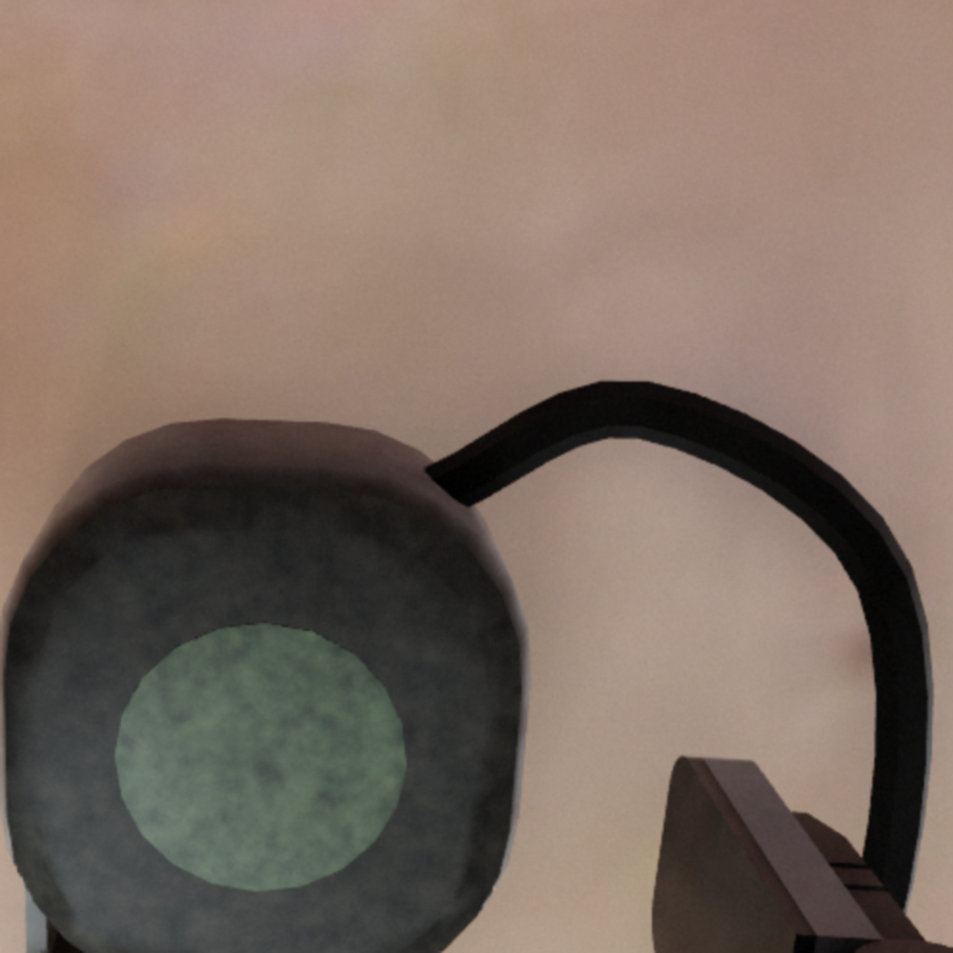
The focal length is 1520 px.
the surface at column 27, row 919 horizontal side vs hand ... Left.
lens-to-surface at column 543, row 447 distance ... 157 mm.
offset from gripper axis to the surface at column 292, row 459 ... 2 mm right, 34 mm up.
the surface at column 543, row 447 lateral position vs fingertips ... 28 mm right.
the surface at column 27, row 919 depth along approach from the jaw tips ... 14 mm.
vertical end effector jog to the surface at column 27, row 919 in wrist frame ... 21 mm down.
